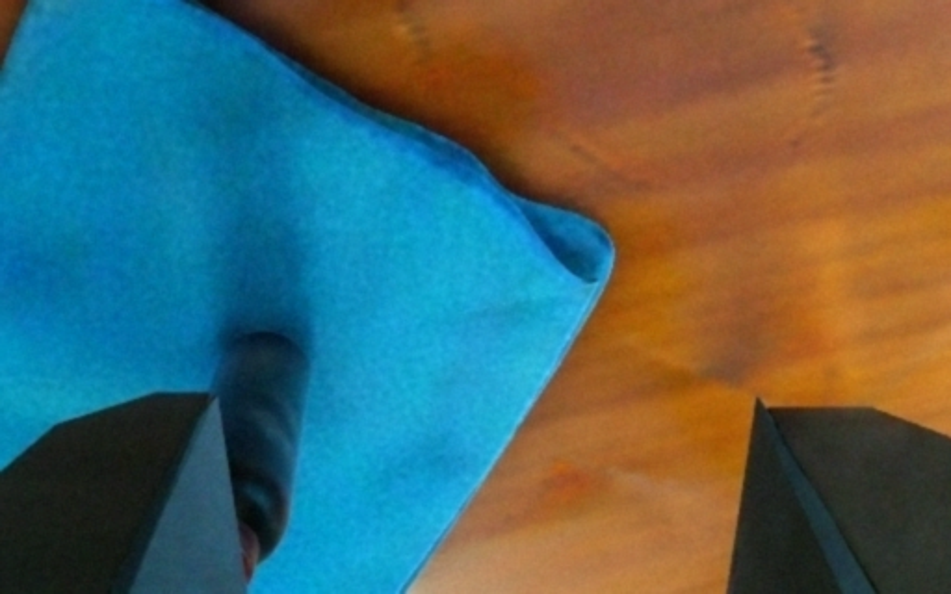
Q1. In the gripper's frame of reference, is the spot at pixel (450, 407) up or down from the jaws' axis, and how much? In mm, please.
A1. 46 mm down

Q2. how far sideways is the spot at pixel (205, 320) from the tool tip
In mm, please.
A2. 47 mm left

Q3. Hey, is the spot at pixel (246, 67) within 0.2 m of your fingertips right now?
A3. yes

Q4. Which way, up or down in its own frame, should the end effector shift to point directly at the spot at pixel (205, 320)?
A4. down

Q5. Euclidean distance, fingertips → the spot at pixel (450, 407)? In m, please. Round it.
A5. 0.10 m

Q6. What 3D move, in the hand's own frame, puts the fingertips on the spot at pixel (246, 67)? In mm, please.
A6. 37 mm left, 16 mm up, 87 mm forward

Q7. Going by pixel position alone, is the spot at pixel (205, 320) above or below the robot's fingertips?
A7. above

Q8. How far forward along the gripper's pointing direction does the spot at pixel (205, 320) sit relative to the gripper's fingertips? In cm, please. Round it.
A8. 8 cm

